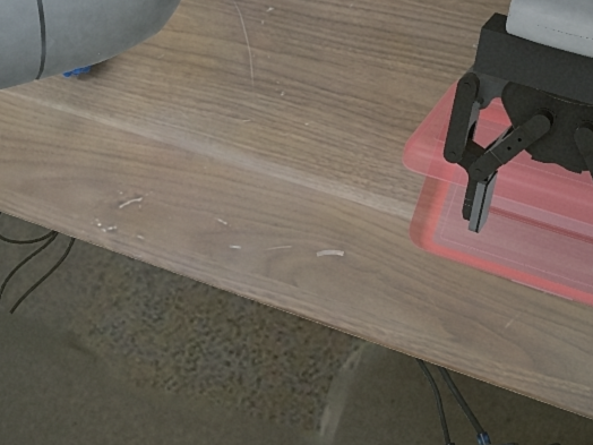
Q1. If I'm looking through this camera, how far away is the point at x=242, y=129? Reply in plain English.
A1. Close to 102.4 cm.

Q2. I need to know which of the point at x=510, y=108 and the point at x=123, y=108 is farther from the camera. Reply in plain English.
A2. Probably the point at x=123, y=108.

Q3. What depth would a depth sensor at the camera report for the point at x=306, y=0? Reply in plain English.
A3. I'd say 102.9 cm.

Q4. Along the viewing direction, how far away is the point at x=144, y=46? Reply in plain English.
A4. Its depth is about 106.4 cm.

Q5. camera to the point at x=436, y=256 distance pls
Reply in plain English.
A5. 95.9 cm, roughly.

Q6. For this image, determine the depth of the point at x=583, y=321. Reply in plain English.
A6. Estimated at 91.9 cm.

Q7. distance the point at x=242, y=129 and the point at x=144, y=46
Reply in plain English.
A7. About 11.9 cm apart.

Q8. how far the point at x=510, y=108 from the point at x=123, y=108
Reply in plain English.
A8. About 41.3 cm apart.

